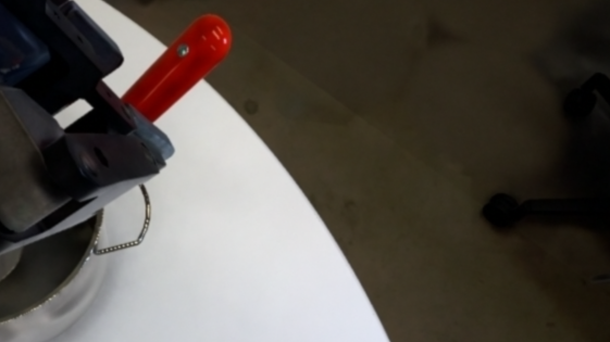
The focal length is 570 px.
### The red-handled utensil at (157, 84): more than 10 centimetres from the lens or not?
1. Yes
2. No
1. Yes

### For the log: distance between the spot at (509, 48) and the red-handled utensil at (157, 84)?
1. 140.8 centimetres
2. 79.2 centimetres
1. 140.8 centimetres

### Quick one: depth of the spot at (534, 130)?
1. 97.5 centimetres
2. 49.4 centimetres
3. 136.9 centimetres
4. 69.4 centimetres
3. 136.9 centimetres

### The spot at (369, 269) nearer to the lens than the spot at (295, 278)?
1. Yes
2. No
2. No

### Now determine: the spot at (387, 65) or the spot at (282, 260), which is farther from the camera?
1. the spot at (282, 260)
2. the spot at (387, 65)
2. the spot at (387, 65)

